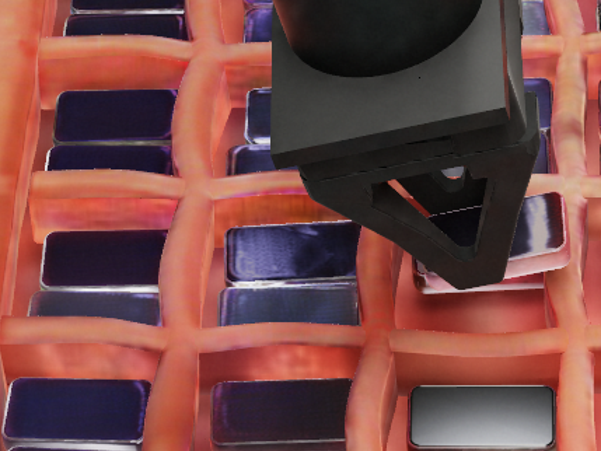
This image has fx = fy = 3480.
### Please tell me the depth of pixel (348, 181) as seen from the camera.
96.3 centimetres.

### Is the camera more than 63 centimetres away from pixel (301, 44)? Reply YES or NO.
YES.

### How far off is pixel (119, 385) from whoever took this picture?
103.1 centimetres.

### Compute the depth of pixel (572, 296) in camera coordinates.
103.4 centimetres.

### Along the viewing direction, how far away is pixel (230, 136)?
112.0 centimetres.

